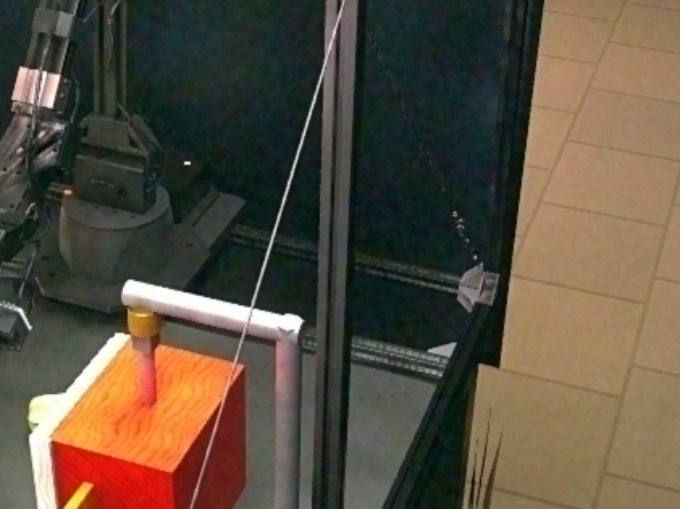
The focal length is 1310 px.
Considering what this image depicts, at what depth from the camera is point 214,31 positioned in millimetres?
1611

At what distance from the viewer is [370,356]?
146.6cm

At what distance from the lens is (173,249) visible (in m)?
1.560

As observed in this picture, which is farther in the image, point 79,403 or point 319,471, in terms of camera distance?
point 79,403

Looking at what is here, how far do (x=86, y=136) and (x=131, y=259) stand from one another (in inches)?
5.82

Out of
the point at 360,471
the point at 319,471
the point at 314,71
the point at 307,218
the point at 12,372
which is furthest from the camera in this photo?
the point at 307,218

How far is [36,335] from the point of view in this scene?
1.488 metres

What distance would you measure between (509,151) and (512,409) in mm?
1223

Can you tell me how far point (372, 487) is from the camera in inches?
51.16

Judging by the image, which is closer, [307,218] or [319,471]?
[319,471]

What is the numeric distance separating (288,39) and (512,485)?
1.164m

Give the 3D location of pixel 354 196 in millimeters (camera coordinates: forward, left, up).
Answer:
(842, -9, 37)

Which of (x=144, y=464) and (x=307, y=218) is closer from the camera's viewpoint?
(x=144, y=464)

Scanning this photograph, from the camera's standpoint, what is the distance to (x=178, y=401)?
3.549ft

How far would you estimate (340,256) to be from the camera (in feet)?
2.803

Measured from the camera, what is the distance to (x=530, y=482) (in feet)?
7.919

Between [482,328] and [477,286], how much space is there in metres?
0.078

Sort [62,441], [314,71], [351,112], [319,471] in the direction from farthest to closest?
1. [314,71]
2. [62,441]
3. [319,471]
4. [351,112]

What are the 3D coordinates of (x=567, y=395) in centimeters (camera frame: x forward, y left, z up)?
(262.8, -45.6, -28.1)

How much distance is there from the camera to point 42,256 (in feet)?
5.076

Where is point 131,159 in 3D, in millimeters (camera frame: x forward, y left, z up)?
(1486, 236, 108)

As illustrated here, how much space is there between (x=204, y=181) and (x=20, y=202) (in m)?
0.422

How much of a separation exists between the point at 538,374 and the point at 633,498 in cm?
37.8
